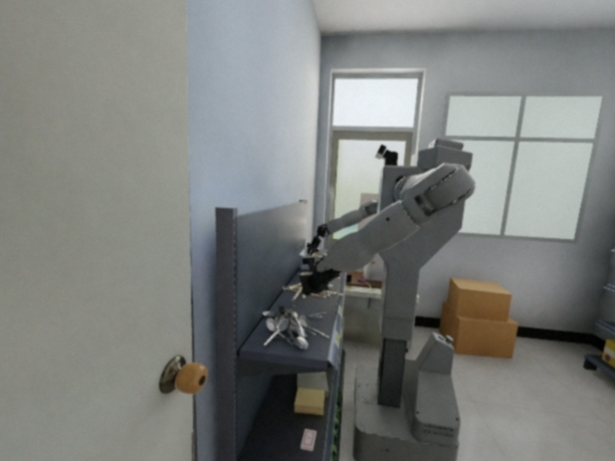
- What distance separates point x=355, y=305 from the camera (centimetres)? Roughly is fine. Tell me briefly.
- Looking through the camera, point x=355, y=305 is about 228 centimetres away.
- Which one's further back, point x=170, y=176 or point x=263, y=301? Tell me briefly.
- Of point x=170, y=176 and point x=263, y=301, the more remote from the camera is point x=263, y=301.
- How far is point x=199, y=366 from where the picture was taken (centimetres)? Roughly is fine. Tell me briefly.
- Point x=199, y=366 appears at a camera distance of 53 centimetres.
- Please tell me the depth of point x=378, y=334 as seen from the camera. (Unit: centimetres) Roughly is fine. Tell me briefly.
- The distance between the lens and point x=378, y=334 is 229 centimetres.
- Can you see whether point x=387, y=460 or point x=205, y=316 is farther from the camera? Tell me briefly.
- Of the pair point x=387, y=460 and point x=205, y=316, the one farther out is point x=387, y=460.
